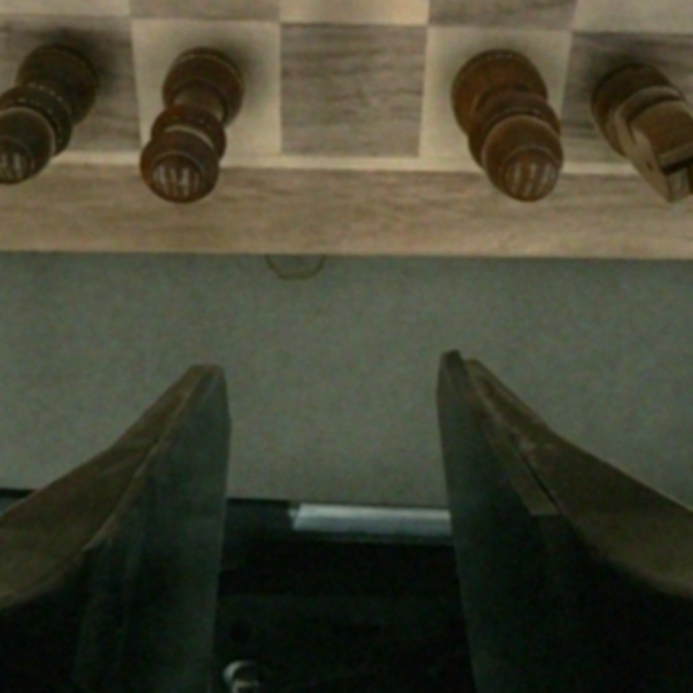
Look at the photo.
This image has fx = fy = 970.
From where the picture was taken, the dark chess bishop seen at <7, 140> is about 0.168 m away.
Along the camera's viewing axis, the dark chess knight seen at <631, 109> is 0.186 m out.
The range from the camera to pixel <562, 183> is 0.220 m.
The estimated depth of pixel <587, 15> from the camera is 0.197 m.
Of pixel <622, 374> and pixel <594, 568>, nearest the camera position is pixel <594, 568>.
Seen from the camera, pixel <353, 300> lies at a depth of 0.268 m.
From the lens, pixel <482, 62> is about 0.196 m away.
